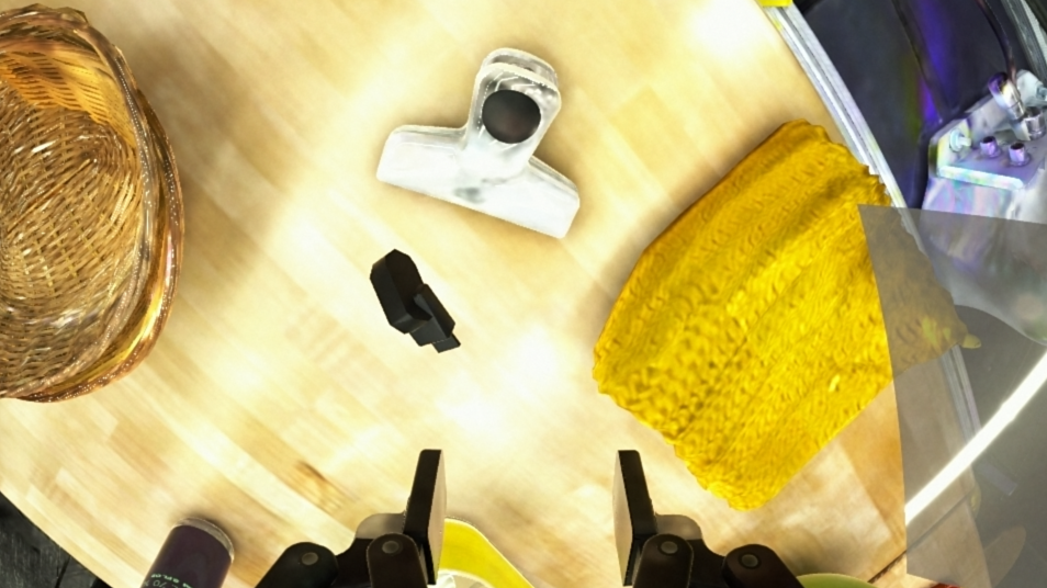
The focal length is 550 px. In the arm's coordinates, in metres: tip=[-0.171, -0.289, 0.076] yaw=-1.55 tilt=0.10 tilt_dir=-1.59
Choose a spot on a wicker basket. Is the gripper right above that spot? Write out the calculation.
Wicker basket: pixel (68, 343)
Spot straight below the gripper: (507, 328)
Error right in the image ≈ -0.205 m
Error up in the image ≈ 0.024 m, after correcting for the viewing angle (in raw pixels, the point is below the landing spot)
Image right, in the arm's axes = (cos(yaw), sin(yaw)) = (cos(-1.55), sin(-1.55)) = (0.021, -1.000)
Image up, in the arm's axes = (-sin(yaw), cos(yaw)) = (1.000, 0.021)
Move = error right * image right + error up * image up = -0.205 * (0.021, -1.000) + 0.024 * (1.000, 0.021) = (0.020, 0.206) m
New position = tip + move = (-0.171, -0.289) + (0.020, 0.206) = (-0.151, -0.083) m
Length of the move = sqrt(0.020^2 + 0.206^2) = 0.207 m
Lined up (within 0.02 m)? 0.207 >= 0.02, so no
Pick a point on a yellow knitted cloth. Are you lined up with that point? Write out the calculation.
Yellow knitted cloth: pixel (768, 258)
Spot straight below the gripper: (507, 328)
Error right in the image ≈ 0.110 m
Error up in the image ≈ 0.047 m
Image right, in the arm's axes = (cos(yaw), sin(yaw)) = (cos(-1.55), sin(-1.55)) = (0.021, -1.000)
Image up, in the arm's axes = (-sin(yaw), cos(yaw)) = (1.000, 0.021)
Move = error right * image right + error up * image up = 0.110 * (0.021, -1.000) + 0.047 * (1.000, 0.021) = (0.049, -0.109) m
New position = tip + move = (-0.171, -0.289) + (0.049, -0.109) = (-0.122, -0.398) m
Length of the move = sqrt(0.049^2 + (-0.109)^2) = 0.120 m
Lined up (within 0.02 m)? 0.120 >= 0.02, so no
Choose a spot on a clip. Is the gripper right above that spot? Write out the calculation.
Clip: pixel (476, 177)
Spot straight below the gripper: (507, 328)
Error right in the image ≈ -0.012 m
Error up in the image ≈ 0.076 m
Image right, in the arm's axes = (cos(yaw), sin(yaw)) = (cos(-1.55), sin(-1.55)) = (0.021, -1.000)
Image up, in the arm's axes = (-sin(yaw), cos(yaw)) = (1.000, 0.021)
Move = error right * image right + error up * image up = -0.012 * (0.021, -1.000) + 0.076 * (1.000, 0.021) = (0.076, 0.014) m
New position = tip + move = (-0.171, -0.289) + (0.076, 0.014) = (-0.095, -0.275) m
Length of the move = sqrt(0.076^2 + 0.014^2) = 0.077 m
Lined up (within 0.02 m)? 0.077 >= 0.02, so no
